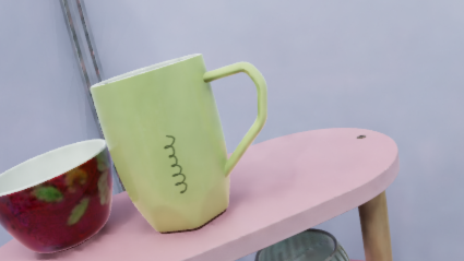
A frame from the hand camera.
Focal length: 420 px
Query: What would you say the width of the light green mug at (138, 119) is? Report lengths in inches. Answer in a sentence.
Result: Edge to edge, the light green mug at (138, 119) spans 4.2 in.
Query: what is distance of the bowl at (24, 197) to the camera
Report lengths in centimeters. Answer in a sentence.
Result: The bowl at (24, 197) lies at roughly 26.3 cm from the camera.
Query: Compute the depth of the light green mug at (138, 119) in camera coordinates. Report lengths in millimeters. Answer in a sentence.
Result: The estimated depth of the light green mug at (138, 119) from the camera is 251 mm.
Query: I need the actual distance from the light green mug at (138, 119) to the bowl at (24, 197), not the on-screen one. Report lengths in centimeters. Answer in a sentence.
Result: The distance separating the light green mug at (138, 119) and the bowl at (24, 197) is roughly 10.2 cm.
